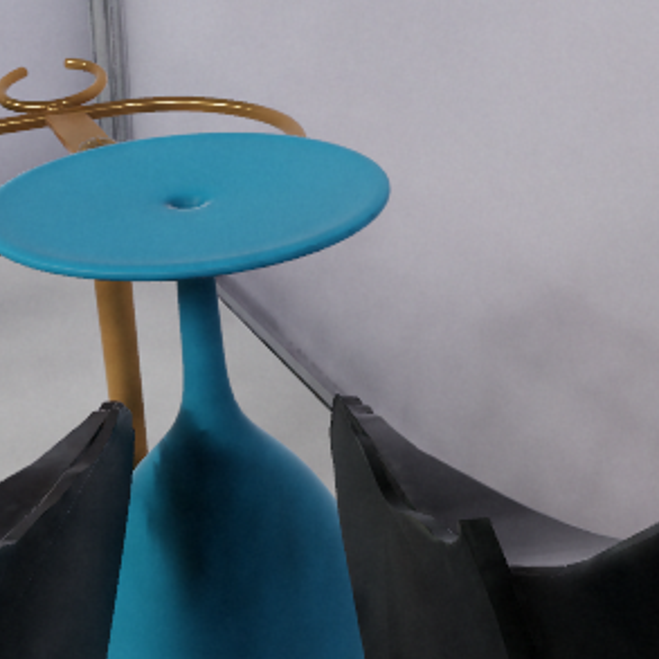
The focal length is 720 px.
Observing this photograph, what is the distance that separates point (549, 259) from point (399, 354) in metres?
0.175

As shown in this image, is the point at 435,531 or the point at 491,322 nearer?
the point at 435,531

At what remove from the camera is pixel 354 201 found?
0.123 m

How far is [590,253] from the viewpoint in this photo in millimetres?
401

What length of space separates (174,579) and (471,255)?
35.9 cm

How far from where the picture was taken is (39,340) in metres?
0.623

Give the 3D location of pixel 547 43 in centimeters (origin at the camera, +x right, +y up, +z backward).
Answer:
(11.3, 15.0, -37.6)

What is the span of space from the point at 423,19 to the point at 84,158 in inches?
13.58

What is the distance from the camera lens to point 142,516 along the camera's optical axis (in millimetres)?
157

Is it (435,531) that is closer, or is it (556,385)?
(435,531)

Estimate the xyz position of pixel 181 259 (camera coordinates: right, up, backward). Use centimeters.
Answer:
(-2.2, 1.0, -10.3)

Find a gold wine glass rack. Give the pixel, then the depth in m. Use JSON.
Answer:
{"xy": [64, 122], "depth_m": 0.187}

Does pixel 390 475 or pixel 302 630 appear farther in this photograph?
pixel 302 630

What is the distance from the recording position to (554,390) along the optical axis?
45.6 centimetres

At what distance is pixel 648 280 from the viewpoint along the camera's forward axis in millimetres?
380

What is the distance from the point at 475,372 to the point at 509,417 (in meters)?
0.036

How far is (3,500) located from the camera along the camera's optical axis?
9.2cm

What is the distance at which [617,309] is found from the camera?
15.76 inches
